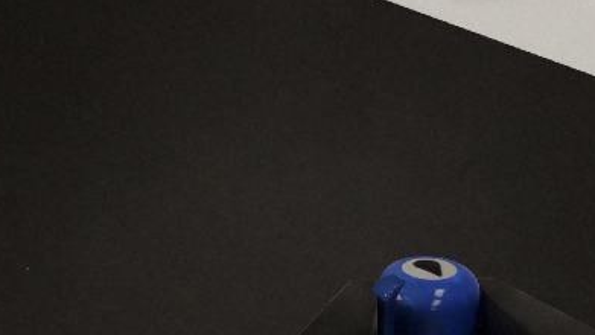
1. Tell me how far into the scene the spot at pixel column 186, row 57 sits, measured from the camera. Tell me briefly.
0.449m, roughly.
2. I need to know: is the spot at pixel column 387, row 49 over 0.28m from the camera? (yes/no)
yes
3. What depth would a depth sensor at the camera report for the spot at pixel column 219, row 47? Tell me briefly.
Estimated at 0.460m.
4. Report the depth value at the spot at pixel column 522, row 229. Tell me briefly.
The camera is 0.393m from the spot at pixel column 522, row 229.
